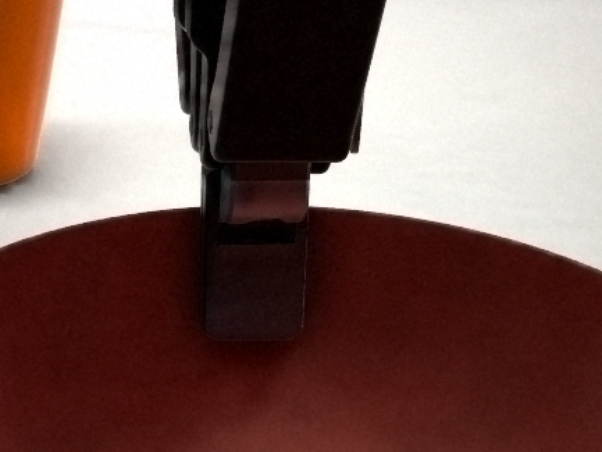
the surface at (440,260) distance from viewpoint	43.6cm
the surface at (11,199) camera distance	70.8cm
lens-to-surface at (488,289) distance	43.3cm
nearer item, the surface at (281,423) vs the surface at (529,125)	the surface at (281,423)
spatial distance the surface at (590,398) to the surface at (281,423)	6.7cm
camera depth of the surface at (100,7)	89.6cm
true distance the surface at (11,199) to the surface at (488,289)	31.0cm
